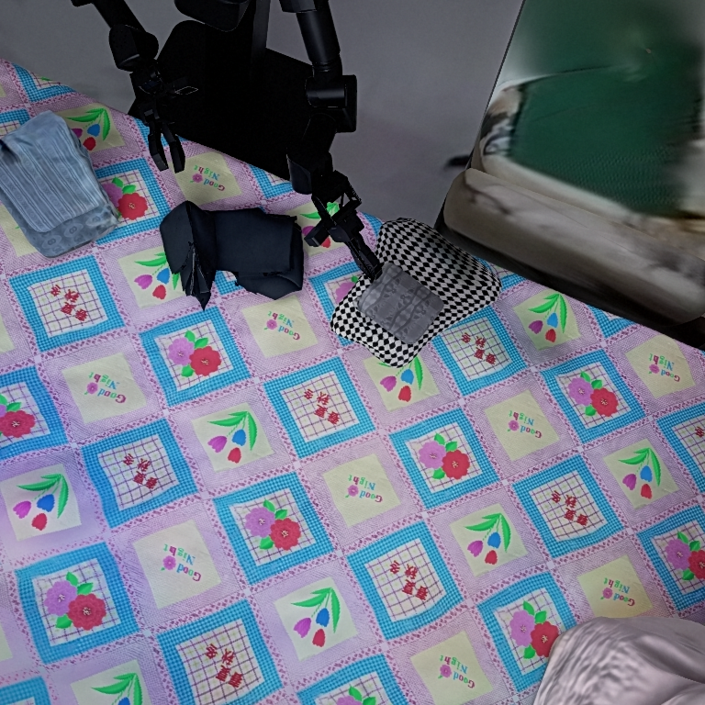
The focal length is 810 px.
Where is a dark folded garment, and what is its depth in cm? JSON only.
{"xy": [198, 256], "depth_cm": 211.0}
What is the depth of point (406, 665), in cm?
191.9
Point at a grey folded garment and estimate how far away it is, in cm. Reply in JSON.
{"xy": [406, 317], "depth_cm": 203.7}
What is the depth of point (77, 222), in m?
2.093
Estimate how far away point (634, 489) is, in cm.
216.2
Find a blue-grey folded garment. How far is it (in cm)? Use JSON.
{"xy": [61, 200], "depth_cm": 205.9}
